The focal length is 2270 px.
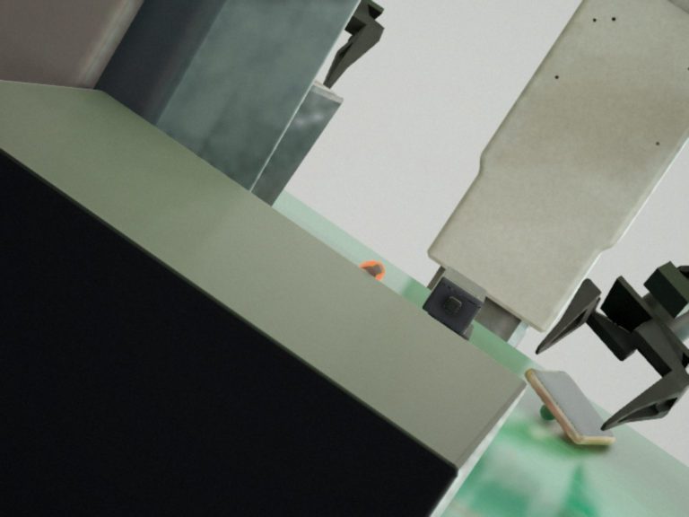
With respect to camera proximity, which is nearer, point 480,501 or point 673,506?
point 480,501

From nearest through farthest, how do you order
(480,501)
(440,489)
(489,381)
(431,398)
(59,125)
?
(440,489) < (431,398) < (59,125) < (489,381) < (480,501)

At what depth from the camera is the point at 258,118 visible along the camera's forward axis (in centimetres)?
124.0

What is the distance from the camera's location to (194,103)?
3.785 feet

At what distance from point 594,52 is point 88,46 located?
151.2cm

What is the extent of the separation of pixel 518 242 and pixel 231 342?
5.883ft

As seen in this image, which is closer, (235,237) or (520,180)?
(235,237)

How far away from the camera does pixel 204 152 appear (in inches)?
47.25

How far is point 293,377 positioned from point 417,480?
56 millimetres

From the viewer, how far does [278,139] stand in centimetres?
128.3

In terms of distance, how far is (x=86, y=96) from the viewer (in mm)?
1063

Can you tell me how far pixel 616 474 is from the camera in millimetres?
2012

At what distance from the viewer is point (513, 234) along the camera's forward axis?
2.573 m

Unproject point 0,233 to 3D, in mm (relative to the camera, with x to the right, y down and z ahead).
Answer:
(-123, -9, 812)

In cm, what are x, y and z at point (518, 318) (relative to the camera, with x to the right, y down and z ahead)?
(19.8, 6.8, 259.4)

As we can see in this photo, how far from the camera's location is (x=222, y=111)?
46.91 inches

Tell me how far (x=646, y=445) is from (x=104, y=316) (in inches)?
61.21
